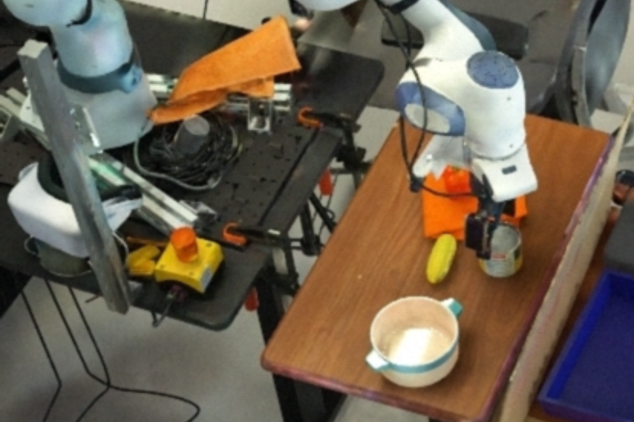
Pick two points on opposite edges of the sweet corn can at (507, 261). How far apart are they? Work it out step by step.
Physical span ≈ 6.0 cm
Edges: (483, 270), (522, 257)
Span in the image = sqrt((522 - 483)^2 + (270 - 257)^2) = 41 px
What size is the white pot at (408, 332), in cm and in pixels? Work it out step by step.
Physical span ≈ 13.5 cm
Edges: (409, 386), (418, 296)
Span in the image = sqrt((418 - 409)^2 + (386 - 296)^2) = 90 px
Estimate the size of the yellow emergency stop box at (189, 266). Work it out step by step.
Physical span ≈ 10.4 cm
Edges: (170, 300), (204, 240)
Span in the image = sqrt((204 - 170)^2 + (300 - 240)^2) = 69 px
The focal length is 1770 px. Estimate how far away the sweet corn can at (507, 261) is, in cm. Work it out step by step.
Depth = focal length * physical span / span in the image = 1770 * 6.0 / 41 = 259.0 cm
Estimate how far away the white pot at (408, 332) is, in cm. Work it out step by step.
Depth = focal length * physical span / span in the image = 1770 * 13.5 / 90 = 265.5 cm
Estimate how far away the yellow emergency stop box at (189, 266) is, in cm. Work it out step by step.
Depth = focal length * physical span / span in the image = 1770 * 10.4 / 69 = 266.8 cm
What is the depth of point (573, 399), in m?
2.626
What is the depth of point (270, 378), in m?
3.458
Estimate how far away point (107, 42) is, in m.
2.662
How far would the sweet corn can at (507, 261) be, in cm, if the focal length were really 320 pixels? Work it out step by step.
Depth = focal length * physical span / span in the image = 320 * 6.0 / 41 = 46.8 cm
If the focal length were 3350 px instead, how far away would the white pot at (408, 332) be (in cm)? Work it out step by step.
Depth = focal length * physical span / span in the image = 3350 * 13.5 / 90 = 502.5 cm
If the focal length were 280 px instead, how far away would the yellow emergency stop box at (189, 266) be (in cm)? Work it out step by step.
Depth = focal length * physical span / span in the image = 280 * 10.4 / 69 = 42.2 cm
